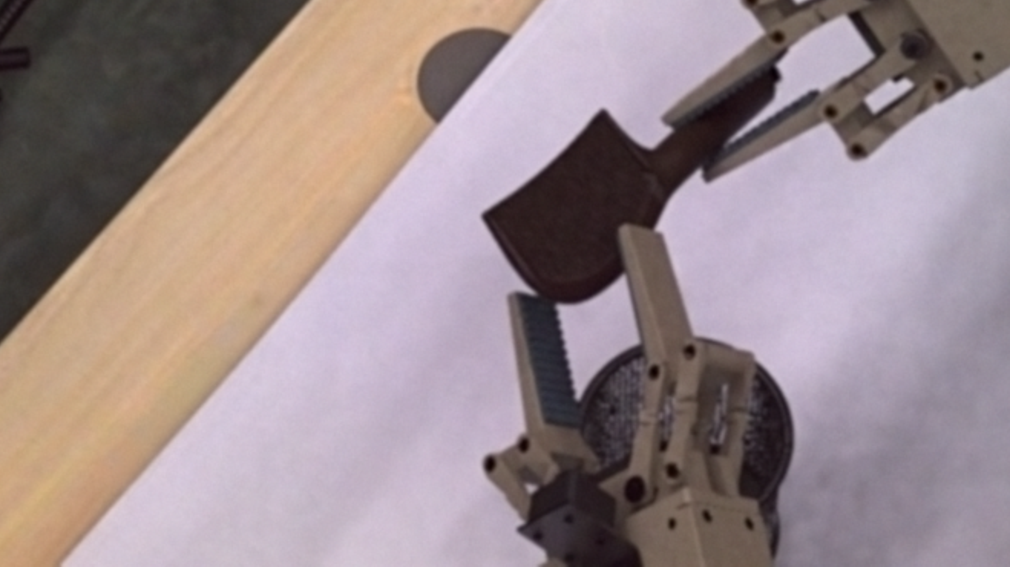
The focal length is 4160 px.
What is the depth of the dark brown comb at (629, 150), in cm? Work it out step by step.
Real span ≈ 4.4 cm
Endpoints: (596, 113), (671, 198)
Span in pixels = √((671 − 596)² + (198 − 113)²) = 113 px
Distance from the camera = focal length × real span ÷ span in pixels = 4160 × 4.4 ÷ 113 = 162.0 cm
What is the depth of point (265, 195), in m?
1.900
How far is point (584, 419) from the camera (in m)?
1.704
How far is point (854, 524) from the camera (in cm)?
178.3
